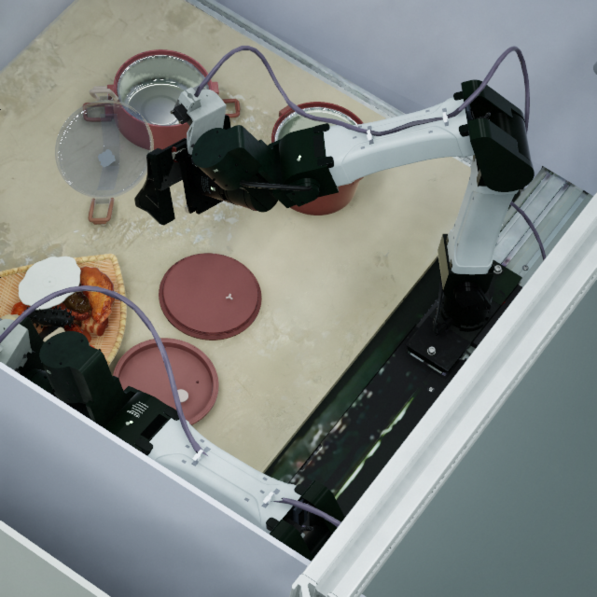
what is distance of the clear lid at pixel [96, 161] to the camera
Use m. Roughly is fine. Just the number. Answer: 2.9
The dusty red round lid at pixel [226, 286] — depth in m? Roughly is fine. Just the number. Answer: 2.8
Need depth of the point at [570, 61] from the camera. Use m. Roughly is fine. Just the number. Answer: 2.8
